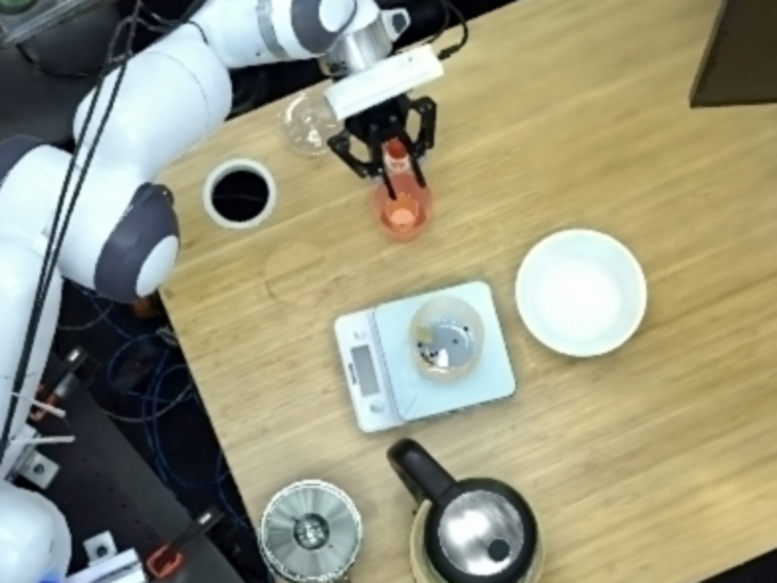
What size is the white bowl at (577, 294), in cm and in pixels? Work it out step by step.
Actual span ≈ 15.6 cm
Edge pixels: (535, 247), (627, 338)
Apparent span = √((627 − 535)² + (338 − 247)²) = 129 px
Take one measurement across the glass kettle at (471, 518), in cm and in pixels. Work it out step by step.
Actual span ≈ 13.7 cm
Edge pixels: (412, 531), (534, 505)
Apparent span = √((534 − 412)² + (531 − 505)²) = 125 px
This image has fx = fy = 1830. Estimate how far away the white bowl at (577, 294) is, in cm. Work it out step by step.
Distance from the camera = focal length × actual span ÷ apparent span = 1830 × 15.6 ÷ 129 = 221.3 cm
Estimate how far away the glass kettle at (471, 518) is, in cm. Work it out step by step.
Distance from the camera = focal length × actual span ÷ apparent span = 1830 × 13.7 ÷ 125 = 200.6 cm
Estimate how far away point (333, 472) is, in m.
2.215
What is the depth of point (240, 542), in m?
2.929
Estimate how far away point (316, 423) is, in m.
2.236
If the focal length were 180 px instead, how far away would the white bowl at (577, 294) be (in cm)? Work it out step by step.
Distance from the camera = focal length × actual span ÷ apparent span = 180 × 15.6 ÷ 129 = 21.8 cm
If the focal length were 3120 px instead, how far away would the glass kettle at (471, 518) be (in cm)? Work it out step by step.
Distance from the camera = focal length × actual span ÷ apparent span = 3120 × 13.7 ÷ 125 = 342.0 cm
